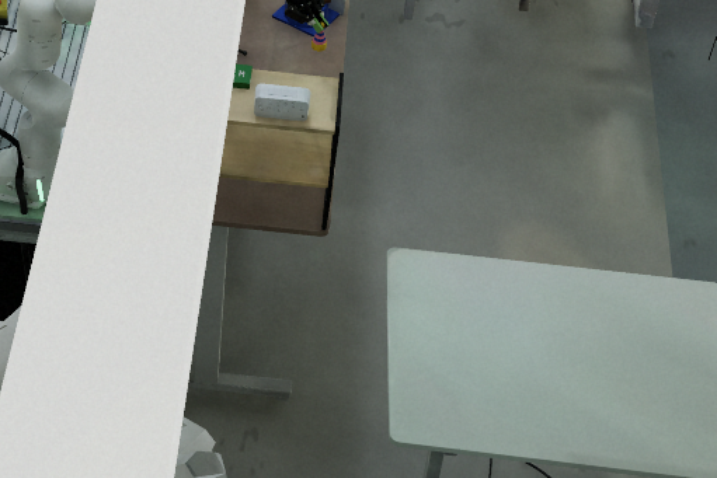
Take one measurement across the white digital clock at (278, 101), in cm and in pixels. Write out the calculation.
Actual size ≈ 13.4 cm
Edge pixels: (254, 99), (309, 105)
Apparent size = √((309 − 254)² + (105 − 99)²) = 55 px
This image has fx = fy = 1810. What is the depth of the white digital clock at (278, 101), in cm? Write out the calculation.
Depth = focal length × actual size / apparent size = 1810 × 13.4 / 55 = 441.0 cm
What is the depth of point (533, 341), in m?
4.385
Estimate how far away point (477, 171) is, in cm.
603.3
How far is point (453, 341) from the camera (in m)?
4.368
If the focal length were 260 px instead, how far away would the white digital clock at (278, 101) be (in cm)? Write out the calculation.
Depth = focal length × actual size / apparent size = 260 × 13.4 / 55 = 63.3 cm
